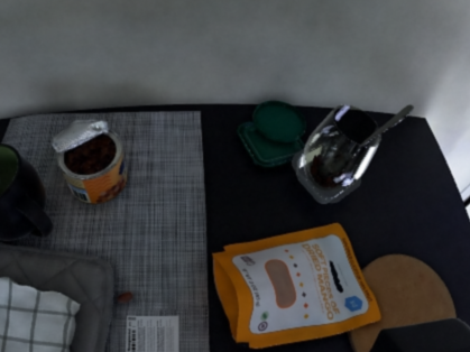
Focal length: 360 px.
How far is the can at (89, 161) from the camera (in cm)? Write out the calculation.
True size: about 8.2 cm
Endpoints: (64, 174), (122, 146)
Size in pixels = sqrt((122 - 64)^2 + (174 - 146)^2) = 64 px
Depth = focal length * true size / size in pixels = 360 * 8.2 / 64 = 46.1 cm
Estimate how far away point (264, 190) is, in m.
0.485
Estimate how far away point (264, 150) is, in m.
0.511
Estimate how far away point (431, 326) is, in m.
0.049
